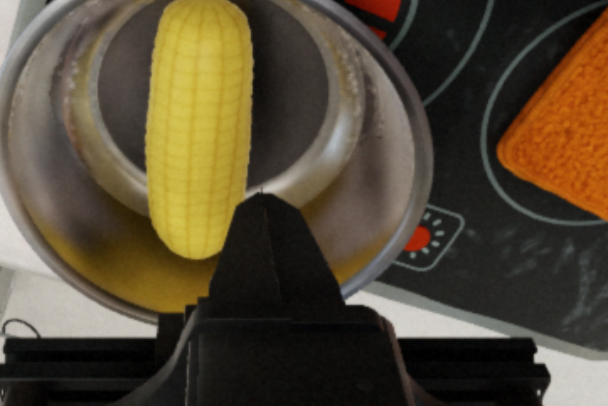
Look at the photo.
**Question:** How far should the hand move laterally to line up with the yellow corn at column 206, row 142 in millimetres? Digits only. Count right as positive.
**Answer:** -13

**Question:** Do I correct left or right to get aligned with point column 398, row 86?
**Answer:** right

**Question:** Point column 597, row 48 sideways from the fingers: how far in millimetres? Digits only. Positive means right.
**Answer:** +105

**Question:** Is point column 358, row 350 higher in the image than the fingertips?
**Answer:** no

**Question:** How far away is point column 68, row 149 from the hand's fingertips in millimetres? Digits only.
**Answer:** 85

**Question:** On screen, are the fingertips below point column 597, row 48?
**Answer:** yes

